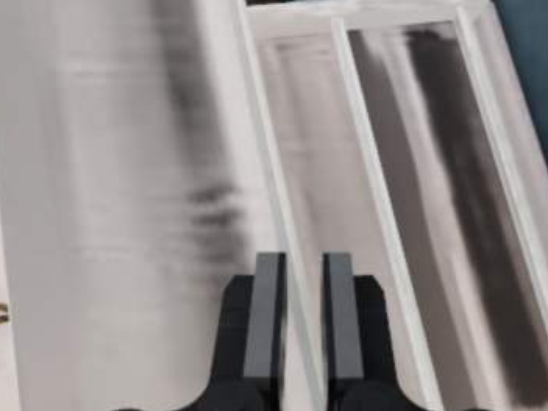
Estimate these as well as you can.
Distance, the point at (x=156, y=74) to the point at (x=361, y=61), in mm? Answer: roughly 126 mm
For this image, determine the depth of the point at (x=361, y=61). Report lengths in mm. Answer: Close to 277 mm.
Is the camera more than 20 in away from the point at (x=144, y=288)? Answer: no
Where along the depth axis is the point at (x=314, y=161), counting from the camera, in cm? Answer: The point at (x=314, y=161) sits about 26.0 cm away.
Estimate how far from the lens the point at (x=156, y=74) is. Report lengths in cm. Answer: The depth is 17.7 cm.
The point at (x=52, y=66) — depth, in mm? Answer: I'd estimate 174 mm.
